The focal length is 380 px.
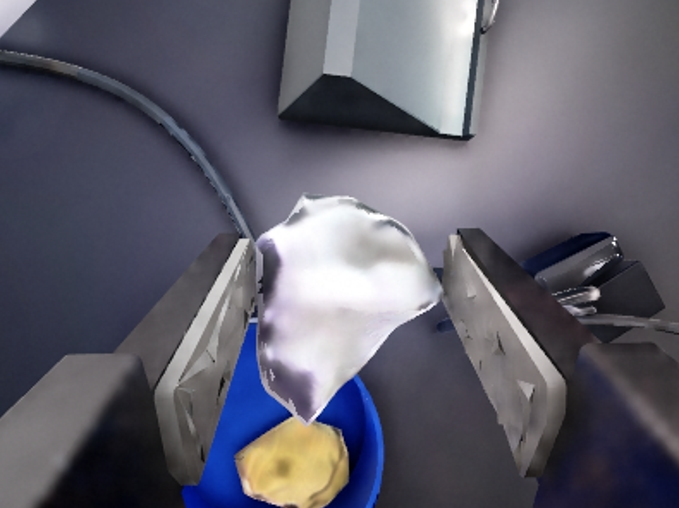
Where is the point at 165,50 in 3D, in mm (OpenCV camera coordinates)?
(-72, -85, 157)

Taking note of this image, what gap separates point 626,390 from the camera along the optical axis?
32 mm

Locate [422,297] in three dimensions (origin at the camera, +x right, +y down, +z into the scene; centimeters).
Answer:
(1.5, 0.8, 7.2)

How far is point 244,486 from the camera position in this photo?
15.3 centimetres

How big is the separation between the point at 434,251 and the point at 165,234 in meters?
0.112

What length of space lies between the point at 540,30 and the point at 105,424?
0.636 ft

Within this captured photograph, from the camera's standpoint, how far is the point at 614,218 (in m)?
0.158

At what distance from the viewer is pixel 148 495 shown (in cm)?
3.9

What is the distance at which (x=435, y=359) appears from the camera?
161 mm

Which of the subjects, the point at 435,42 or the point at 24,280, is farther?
the point at 24,280

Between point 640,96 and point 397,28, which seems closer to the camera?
point 397,28

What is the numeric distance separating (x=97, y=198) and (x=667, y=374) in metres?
0.183

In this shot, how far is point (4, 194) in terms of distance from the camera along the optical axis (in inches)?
6.27

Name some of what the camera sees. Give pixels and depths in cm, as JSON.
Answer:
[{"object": "crumpled white sheet", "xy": [384, 278], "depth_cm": 7.1}]

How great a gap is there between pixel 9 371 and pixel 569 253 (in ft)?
0.741

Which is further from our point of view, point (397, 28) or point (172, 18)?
point (172, 18)

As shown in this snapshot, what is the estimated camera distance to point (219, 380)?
0.177 ft

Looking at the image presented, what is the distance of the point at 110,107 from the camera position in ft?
0.518
